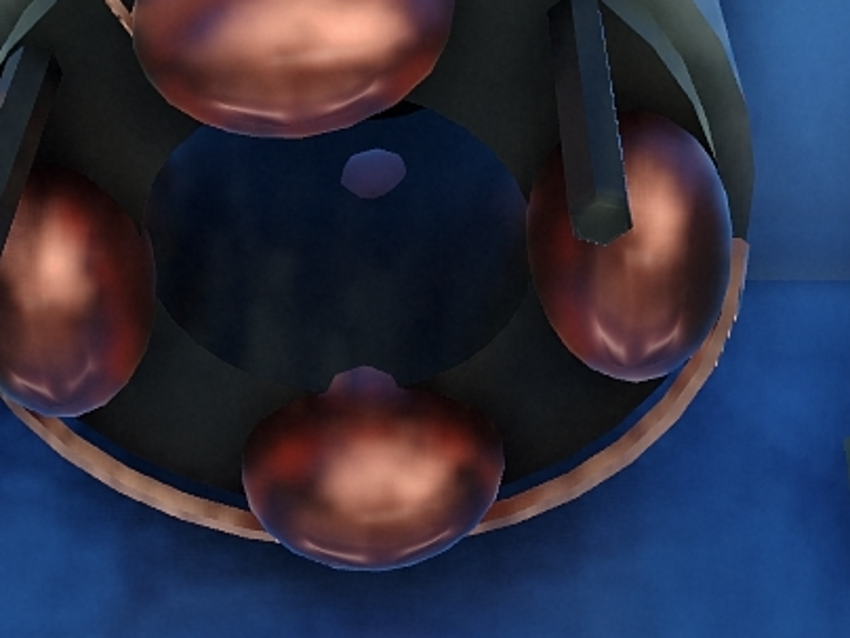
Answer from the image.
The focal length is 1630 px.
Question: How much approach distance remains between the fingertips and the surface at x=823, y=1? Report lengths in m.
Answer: 0.017m

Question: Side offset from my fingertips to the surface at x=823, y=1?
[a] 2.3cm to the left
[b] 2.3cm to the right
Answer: b

